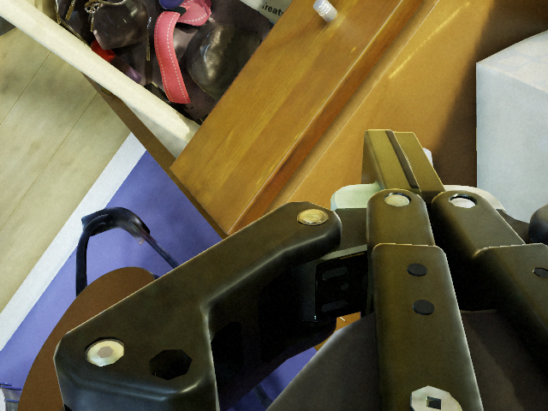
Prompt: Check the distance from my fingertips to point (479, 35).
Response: 33.4 cm.

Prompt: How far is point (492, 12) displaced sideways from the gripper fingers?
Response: Right by 12.9 cm.

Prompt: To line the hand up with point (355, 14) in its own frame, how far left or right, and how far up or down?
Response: Right by 2.9 cm, down by 2.6 cm.

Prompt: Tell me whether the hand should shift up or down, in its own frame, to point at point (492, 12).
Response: Down.

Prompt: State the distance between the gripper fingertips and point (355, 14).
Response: 31.6 cm.

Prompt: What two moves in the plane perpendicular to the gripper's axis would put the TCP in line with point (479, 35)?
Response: Right by 12.0 cm, down by 4.0 cm.

